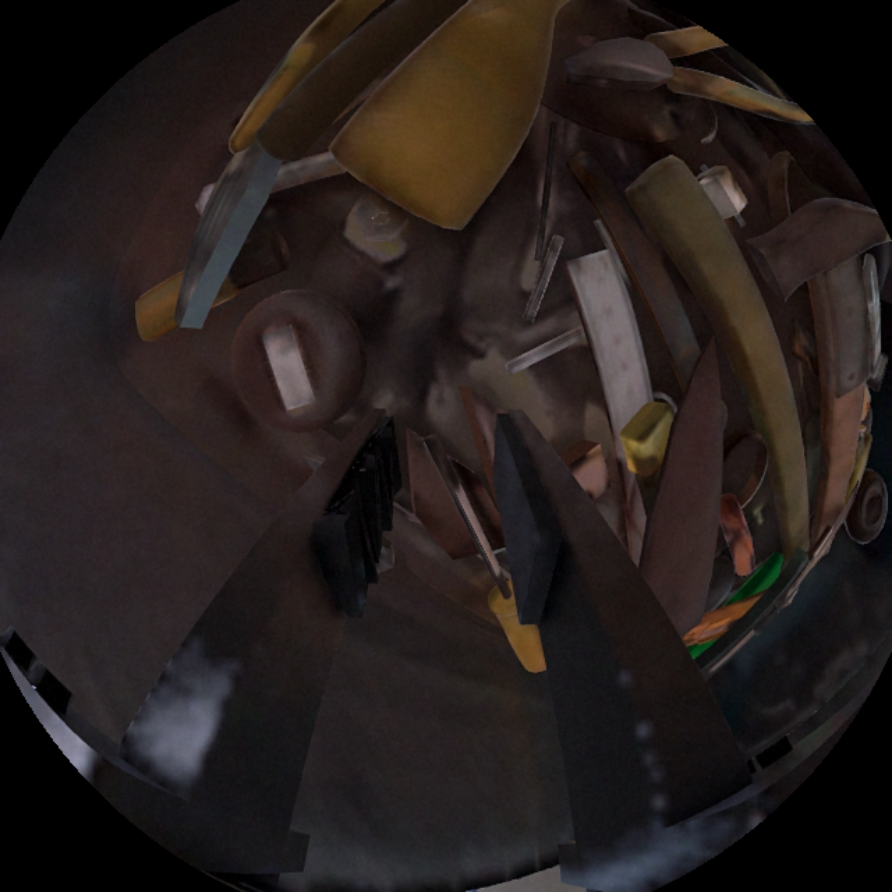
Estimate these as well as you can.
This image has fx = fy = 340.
The lateral offset of the brown wheel near (282, 386) from the gripper fingertips is 2.0 inches left.
In the camera picture, the jaws need to travel toward the point at (750, 333) by going up.
The TCP must translate sideways to align with the yellow handled screwdriver, by 1.5 inches right.
To be level with the yellow handled screwdriver, the gripper must still advance 0.3 inches.
To face the brown wheel near (282, 386) head-on, the arm should shift in its camera frame up.
